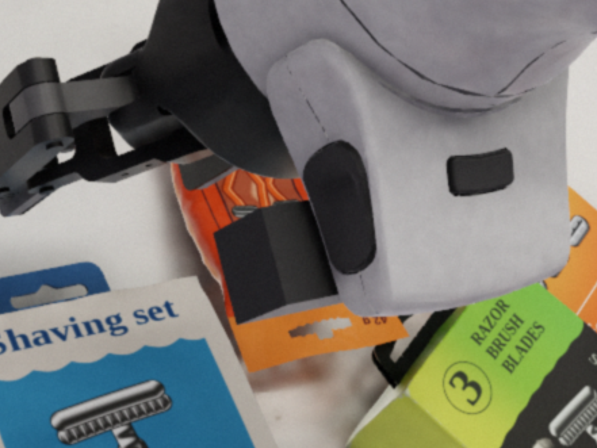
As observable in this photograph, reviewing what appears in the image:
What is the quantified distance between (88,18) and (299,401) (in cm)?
21.0

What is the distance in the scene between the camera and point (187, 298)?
0.549m

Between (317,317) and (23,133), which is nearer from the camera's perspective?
(23,133)

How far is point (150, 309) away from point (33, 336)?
5.0 cm

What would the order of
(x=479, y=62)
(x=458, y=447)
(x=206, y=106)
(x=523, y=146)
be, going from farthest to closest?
(x=458, y=447)
(x=206, y=106)
(x=523, y=146)
(x=479, y=62)

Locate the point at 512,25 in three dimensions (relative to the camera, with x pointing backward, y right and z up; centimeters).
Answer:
(-30.1, 4.6, 4.3)

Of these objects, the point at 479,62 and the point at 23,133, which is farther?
the point at 23,133

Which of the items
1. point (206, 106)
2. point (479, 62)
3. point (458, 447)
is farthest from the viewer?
point (458, 447)

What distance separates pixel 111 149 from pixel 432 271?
146 millimetres

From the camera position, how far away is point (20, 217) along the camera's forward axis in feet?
1.895

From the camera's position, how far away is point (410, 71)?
320 millimetres

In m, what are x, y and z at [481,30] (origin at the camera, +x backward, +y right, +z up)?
(-0.306, 0.040, 0.043)

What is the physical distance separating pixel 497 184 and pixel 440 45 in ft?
0.160

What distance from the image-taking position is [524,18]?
11.71 inches

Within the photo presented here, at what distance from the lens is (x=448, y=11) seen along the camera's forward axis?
30.4 cm

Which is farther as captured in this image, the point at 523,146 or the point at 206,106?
the point at 206,106

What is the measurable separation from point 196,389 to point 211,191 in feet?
0.359

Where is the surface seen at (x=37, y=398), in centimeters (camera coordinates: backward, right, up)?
(-49.7, -9.3, -6.2)

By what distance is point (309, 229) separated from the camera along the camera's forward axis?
35.0cm

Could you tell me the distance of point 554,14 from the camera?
0.950ft

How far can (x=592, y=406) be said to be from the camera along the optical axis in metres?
0.581

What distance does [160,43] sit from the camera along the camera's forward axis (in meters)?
0.389

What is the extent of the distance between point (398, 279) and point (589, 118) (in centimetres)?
47.4
